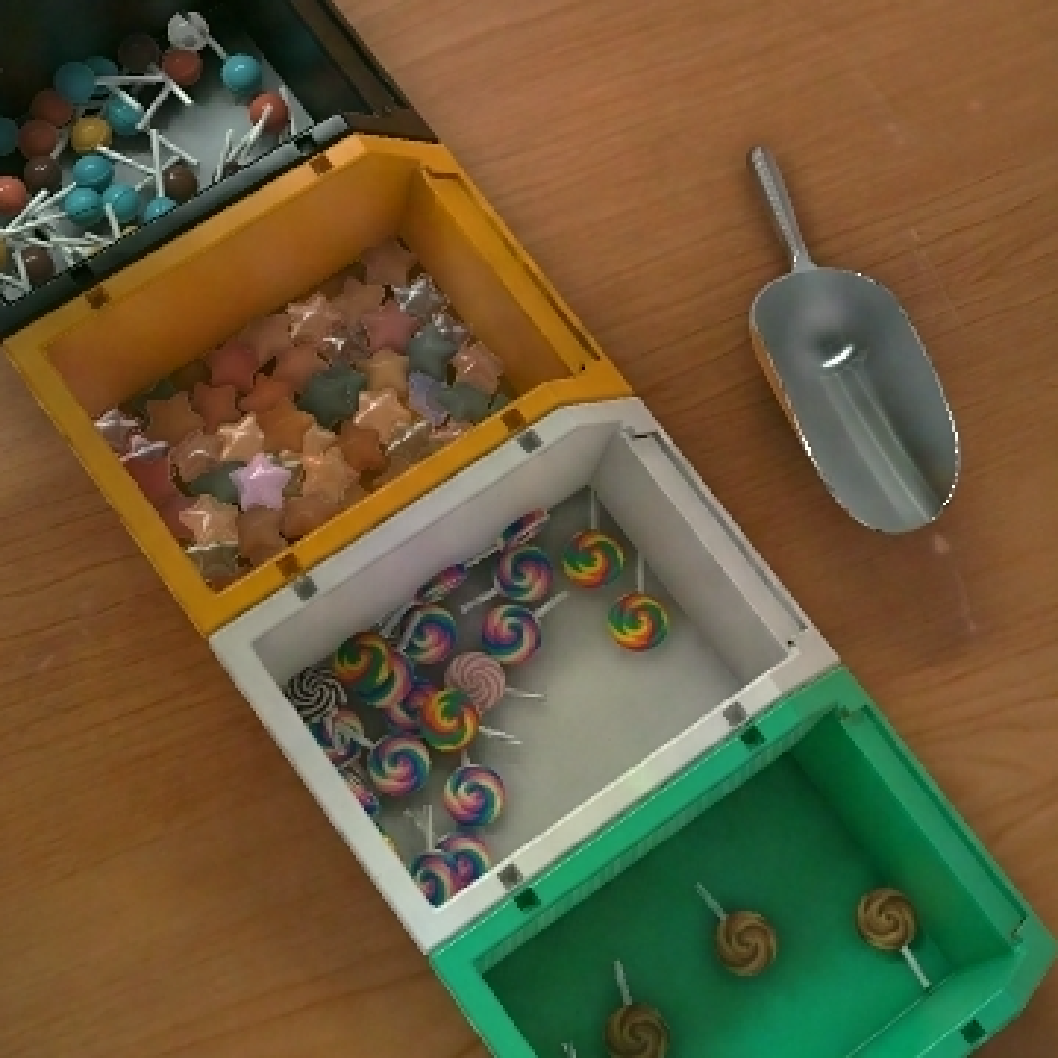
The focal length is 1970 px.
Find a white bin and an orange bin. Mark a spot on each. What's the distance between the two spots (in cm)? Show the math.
White bin: at (603, 736), depth ≈ 69.7 cm
Orange bin: at (142, 333), depth ≈ 67.9 cm
Gap in the image plane ≈ 21.3 cm
Depth gap = 69.7 - 67.9 = 1.8 cm
Total distance = √(gap in the image plane² + depth gap²) = √(21.3² + 1.8²) = 21.4 cm
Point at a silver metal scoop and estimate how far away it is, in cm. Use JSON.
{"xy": [909, 451], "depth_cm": 71.1}
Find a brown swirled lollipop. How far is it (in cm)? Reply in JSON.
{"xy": [742, 944], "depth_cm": 67.4}
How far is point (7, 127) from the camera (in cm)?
73.1
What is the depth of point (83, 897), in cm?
66.8
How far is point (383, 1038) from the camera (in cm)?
66.4
